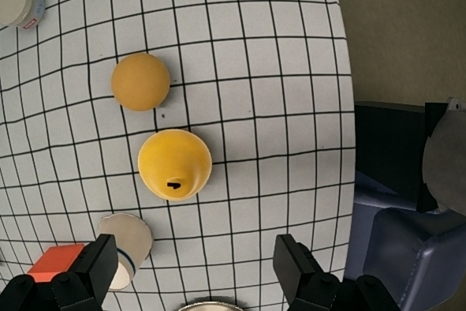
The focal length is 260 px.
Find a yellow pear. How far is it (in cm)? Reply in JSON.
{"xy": [186, 172], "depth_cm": 21.8}
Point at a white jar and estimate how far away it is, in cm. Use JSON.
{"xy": [37, 2], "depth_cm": 23.3}
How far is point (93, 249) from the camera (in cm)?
10.9
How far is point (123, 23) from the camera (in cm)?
25.7
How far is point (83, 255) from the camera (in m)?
0.110
